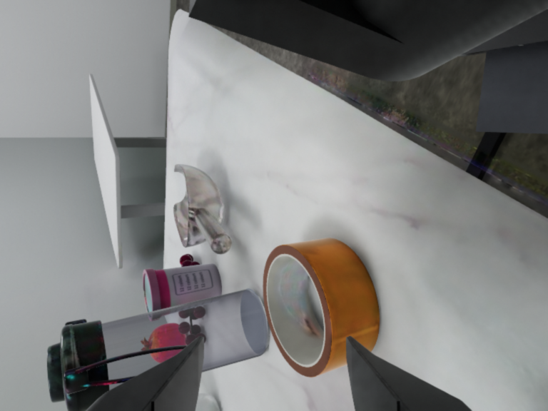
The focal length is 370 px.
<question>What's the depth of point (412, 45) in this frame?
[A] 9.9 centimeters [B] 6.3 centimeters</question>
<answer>B</answer>
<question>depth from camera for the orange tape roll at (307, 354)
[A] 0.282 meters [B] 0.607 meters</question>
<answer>A</answer>
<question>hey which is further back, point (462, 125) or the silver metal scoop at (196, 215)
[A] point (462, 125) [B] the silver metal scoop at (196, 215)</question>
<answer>A</answer>
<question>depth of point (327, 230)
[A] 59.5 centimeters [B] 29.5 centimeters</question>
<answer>B</answer>
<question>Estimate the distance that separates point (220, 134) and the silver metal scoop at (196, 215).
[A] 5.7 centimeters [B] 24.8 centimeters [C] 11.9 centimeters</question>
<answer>C</answer>
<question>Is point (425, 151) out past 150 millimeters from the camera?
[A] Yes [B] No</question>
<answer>A</answer>
